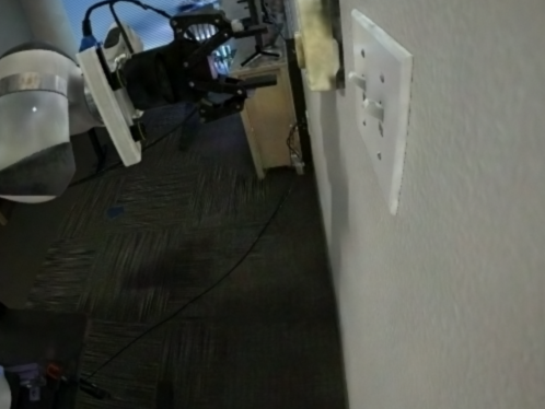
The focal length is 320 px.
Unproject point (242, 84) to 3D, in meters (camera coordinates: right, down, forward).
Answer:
(-0.036, -0.142, 0.359)

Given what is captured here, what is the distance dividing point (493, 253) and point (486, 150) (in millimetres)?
34

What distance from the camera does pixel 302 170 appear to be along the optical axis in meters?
1.986

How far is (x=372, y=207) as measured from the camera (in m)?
0.290

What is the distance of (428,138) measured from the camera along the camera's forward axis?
0.439 feet

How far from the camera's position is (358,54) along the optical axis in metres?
0.222

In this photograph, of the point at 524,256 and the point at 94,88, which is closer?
the point at 524,256

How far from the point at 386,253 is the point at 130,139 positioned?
0.269 meters

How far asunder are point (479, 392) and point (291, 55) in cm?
177.9

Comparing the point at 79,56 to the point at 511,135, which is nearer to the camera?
the point at 511,135

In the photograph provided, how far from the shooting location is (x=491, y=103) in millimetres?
77

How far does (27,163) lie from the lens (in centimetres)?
24.7

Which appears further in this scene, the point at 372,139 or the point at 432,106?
the point at 372,139

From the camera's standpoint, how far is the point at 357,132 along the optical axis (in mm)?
313

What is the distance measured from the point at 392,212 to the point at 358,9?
0.155 meters

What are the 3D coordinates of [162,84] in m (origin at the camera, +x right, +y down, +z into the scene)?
(-0.123, -0.132, 0.323)

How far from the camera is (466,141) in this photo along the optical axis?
0.322 feet
